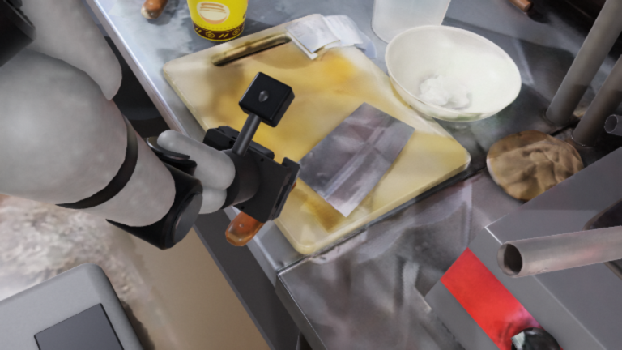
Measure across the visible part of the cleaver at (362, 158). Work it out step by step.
Actual size ≈ 9.7 cm
Opposite edges: (331, 132), (383, 175)
Size in the image = √((383 - 331)² + (175 - 132)²) = 67 px
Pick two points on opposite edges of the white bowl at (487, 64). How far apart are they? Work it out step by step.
Actual size ≈ 20.4 cm
Opposite edges: (385, 52), (517, 96)
Size in the image = √((517 - 385)² + (96 - 52)²) = 139 px
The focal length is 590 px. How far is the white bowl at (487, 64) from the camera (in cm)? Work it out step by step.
Depth = focal length × actual size / size in the image = 590 × 20.4 / 139 = 86.6 cm
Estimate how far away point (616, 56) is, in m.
1.041
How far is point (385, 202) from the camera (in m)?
0.760
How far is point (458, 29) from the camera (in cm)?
94.8
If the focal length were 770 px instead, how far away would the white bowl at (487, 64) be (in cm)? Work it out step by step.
Depth = focal length × actual size / size in the image = 770 × 20.4 / 139 = 113.0 cm
